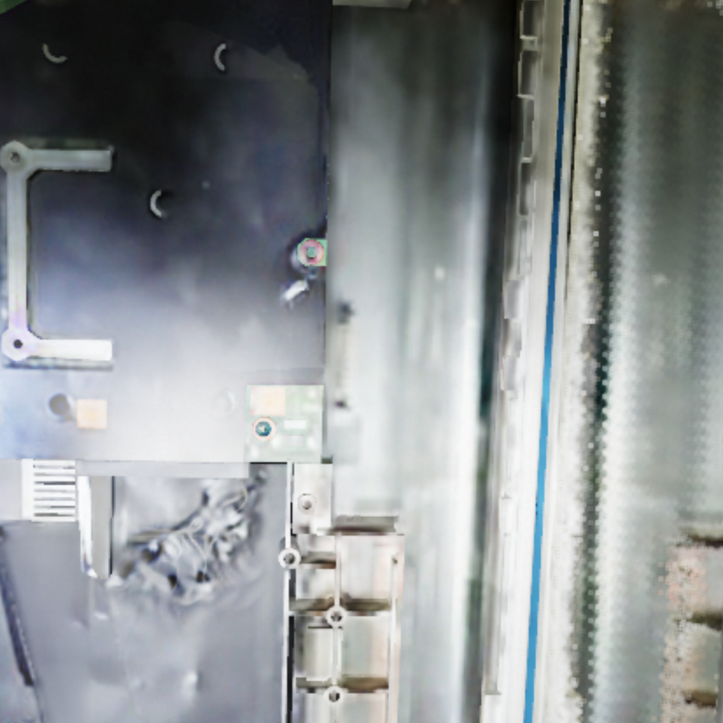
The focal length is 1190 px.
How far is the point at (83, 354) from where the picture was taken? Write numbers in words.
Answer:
twenty-seven centimetres
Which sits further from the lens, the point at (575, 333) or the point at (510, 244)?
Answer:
the point at (510, 244)
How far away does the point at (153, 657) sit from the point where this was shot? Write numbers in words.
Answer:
twenty-nine centimetres
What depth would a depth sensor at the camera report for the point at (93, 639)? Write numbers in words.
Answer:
twenty-nine centimetres
